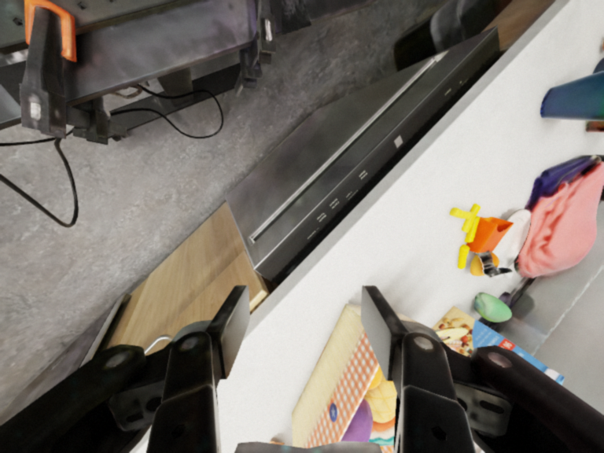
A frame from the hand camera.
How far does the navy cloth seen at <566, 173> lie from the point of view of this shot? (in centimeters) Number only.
47.7
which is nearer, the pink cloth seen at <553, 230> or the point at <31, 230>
pink cloth seen at <553, 230>
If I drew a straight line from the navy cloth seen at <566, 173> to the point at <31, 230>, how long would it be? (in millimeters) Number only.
1657
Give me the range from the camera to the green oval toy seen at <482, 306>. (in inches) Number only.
19.4
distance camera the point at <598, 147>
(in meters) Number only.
0.558
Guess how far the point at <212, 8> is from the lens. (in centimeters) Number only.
23.7
